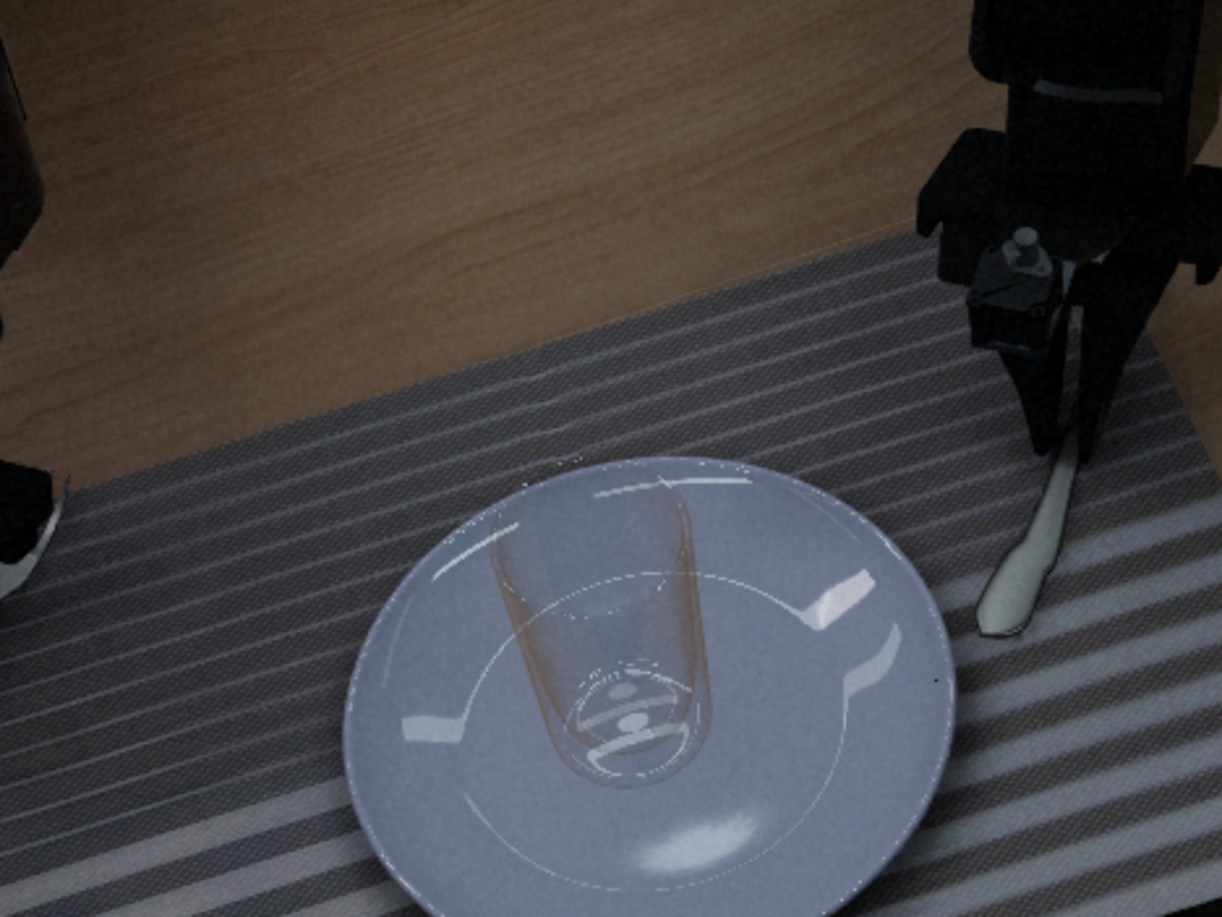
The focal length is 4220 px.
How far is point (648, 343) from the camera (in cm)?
151.0
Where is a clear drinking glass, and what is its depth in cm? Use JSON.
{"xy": [614, 555], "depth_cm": 137.4}
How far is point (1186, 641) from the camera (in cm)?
141.3
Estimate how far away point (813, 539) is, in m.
1.438
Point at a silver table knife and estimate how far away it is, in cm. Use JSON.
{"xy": [1022, 586], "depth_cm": 142.8}
